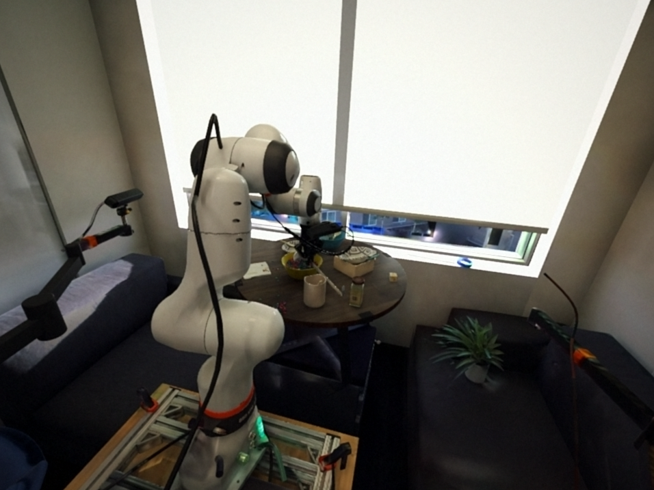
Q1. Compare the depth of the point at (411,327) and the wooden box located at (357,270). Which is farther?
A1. the point at (411,327)

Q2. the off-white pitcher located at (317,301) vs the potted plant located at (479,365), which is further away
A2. the potted plant

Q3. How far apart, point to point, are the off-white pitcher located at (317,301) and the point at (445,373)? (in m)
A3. 1.08 metres

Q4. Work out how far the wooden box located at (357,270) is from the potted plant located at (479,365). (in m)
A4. 0.91 metres

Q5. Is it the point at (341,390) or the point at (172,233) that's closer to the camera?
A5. the point at (341,390)

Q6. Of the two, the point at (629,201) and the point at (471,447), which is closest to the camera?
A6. the point at (471,447)

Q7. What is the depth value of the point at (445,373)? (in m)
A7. 1.63 metres

